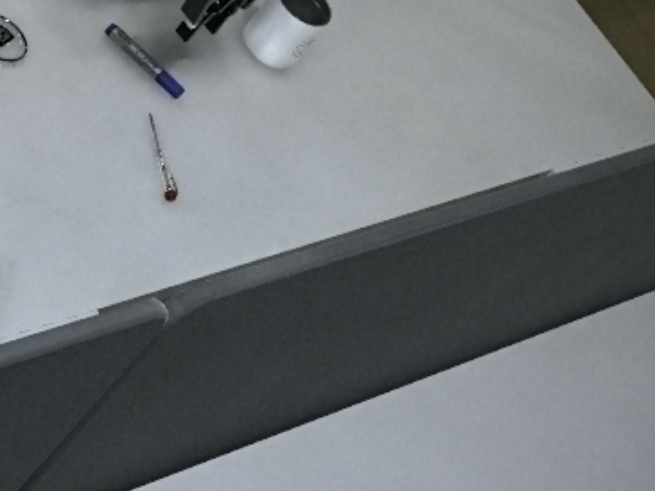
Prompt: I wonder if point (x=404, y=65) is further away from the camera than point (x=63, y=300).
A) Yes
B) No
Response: A

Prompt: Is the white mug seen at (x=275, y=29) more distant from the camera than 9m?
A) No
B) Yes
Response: A

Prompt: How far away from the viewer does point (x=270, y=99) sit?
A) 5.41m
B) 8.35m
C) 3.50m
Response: C

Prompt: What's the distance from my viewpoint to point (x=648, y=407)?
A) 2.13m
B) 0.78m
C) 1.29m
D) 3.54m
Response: D

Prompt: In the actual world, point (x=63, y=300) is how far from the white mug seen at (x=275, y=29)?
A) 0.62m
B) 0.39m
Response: A

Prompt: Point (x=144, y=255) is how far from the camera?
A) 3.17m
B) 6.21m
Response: A

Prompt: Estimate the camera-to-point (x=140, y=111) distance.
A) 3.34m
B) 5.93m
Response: A

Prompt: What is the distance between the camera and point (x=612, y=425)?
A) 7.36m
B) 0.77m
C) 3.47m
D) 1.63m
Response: C

